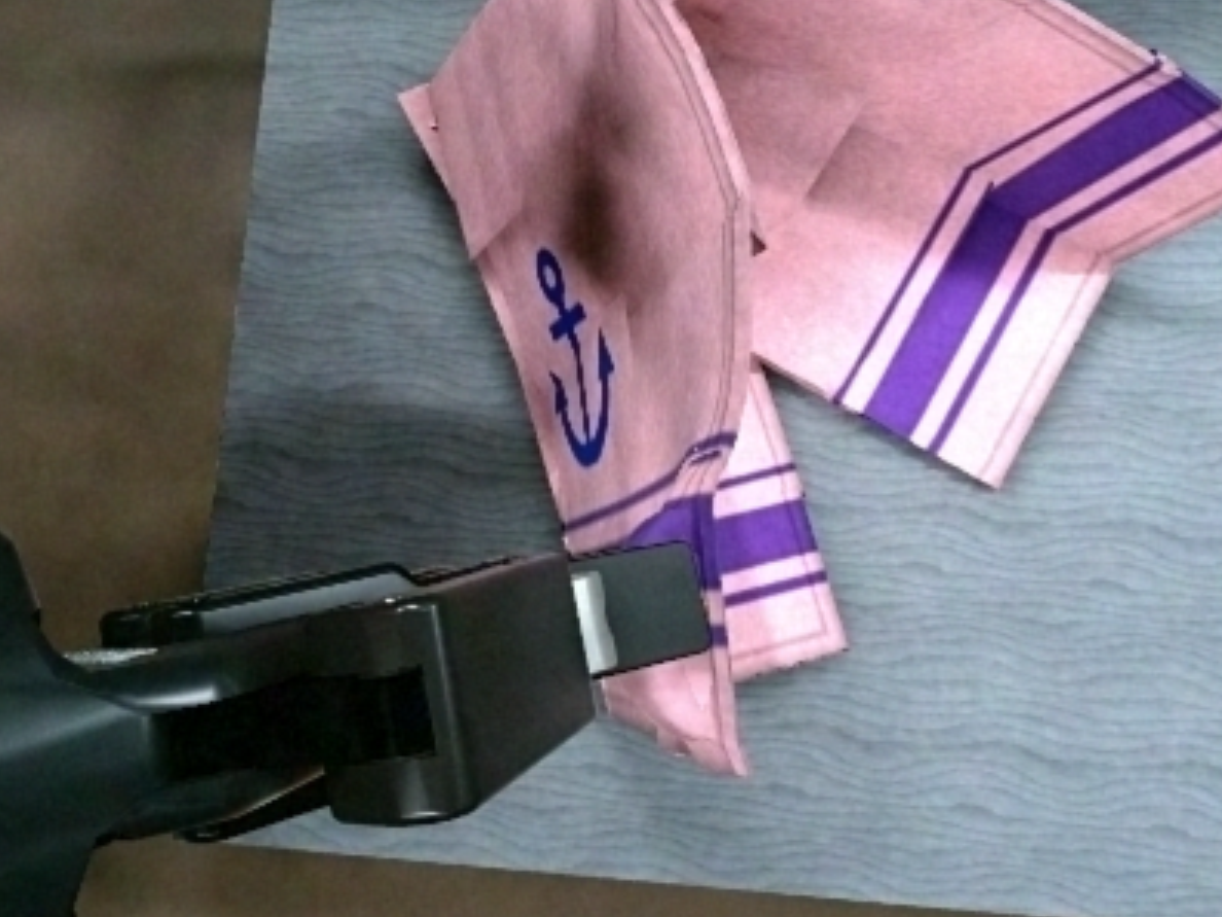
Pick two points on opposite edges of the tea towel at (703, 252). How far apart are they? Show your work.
Real span ≈ 25.0 cm
Endpoints: (444, 63), (1005, 472)
Apparent span = √((1005 − 444)² + (472 − 63)²) = 694 px
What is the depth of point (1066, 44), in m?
0.401
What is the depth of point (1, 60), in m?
0.635
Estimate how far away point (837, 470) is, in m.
0.473
